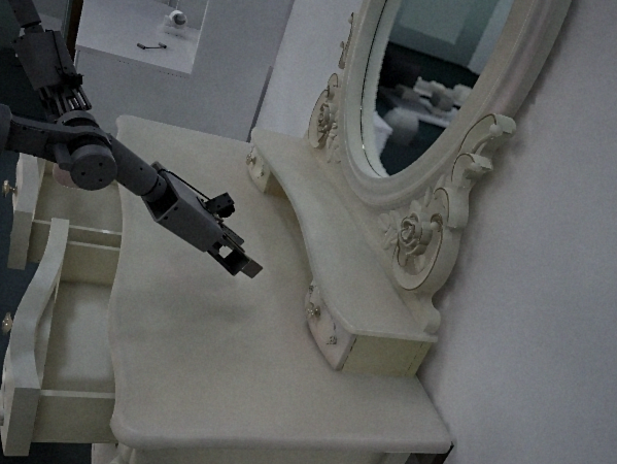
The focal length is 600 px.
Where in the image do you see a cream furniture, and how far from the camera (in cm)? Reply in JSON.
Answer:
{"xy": [379, 199], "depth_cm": 104.8}

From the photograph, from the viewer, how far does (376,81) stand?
1199mm

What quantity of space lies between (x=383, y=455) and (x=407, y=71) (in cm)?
66.3

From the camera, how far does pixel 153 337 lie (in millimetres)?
812

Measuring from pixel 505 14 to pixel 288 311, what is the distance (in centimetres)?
55.7

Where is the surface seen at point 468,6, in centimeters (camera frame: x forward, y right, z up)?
(94.9, 25.4, 35.9)

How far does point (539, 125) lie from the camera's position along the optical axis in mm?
796

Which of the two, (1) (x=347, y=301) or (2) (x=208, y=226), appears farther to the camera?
(1) (x=347, y=301)

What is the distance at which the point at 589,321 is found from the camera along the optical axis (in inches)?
26.28

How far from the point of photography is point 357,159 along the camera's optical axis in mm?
1164

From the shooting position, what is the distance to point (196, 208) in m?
0.76

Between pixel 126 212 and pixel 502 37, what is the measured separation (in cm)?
68.7

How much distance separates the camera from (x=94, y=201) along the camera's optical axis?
133.9 centimetres

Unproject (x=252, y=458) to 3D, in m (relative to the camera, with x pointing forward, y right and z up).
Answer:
(0.791, -0.074, -0.301)

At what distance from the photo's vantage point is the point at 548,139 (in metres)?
0.78

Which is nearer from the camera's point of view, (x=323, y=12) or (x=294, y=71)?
(x=323, y=12)

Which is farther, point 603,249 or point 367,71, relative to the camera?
point 367,71

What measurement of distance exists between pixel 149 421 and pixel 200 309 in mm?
235
